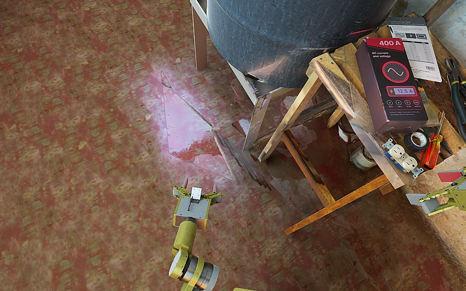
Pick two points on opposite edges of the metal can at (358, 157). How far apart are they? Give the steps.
Real size ≈ 11.3 cm
Opposite edges: (353, 151), (368, 169)
Size in the image = sqrt((368 - 353)^2 + (169 - 151)^2) = 23 px
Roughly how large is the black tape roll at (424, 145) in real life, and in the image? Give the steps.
Real size ≈ 5.8 cm
Opposite edges: (405, 145), (428, 137)
Size in the image = sqrt((428 - 405)^2 + (145 - 137)^2) = 24 px
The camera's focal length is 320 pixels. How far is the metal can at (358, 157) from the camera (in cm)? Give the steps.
Depth = focal length * real size / size in the image = 320 * 11.3 / 23 = 157.2 cm
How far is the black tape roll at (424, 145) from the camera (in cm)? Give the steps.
Depth = focal length * real size / size in the image = 320 * 5.8 / 24 = 77.3 cm
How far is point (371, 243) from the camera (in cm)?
146.9
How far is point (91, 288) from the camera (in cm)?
133.6
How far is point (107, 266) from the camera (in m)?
1.369
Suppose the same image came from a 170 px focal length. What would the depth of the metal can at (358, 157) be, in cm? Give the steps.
Depth = focal length * real size / size in the image = 170 * 11.3 / 23 = 83.5 cm
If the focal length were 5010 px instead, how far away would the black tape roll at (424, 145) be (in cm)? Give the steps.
Depth = focal length * real size / size in the image = 5010 * 5.8 / 24 = 1210.8 cm
